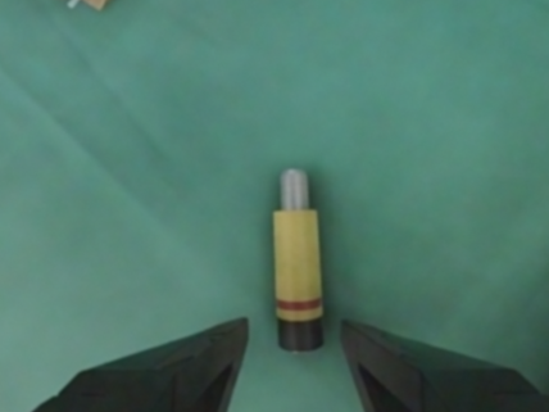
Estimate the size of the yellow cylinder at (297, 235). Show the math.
Actual size ≈ 8.3 cm
Edge pixels: (295, 169), (301, 352)
Size in pixels = √((301 - 295)² + (352 - 169)²) = 183 px
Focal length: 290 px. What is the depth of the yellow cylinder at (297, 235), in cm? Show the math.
Distance = focal length × actual size / size in pixels = 290 × 8.3 / 183 = 13.2 cm
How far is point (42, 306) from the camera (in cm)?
16.9
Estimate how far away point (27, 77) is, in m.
0.203
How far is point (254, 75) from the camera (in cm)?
18.1
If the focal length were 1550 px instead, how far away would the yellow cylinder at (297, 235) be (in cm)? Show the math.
Distance = focal length × actual size / size in pixels = 1550 × 8.3 / 183 = 70.3 cm
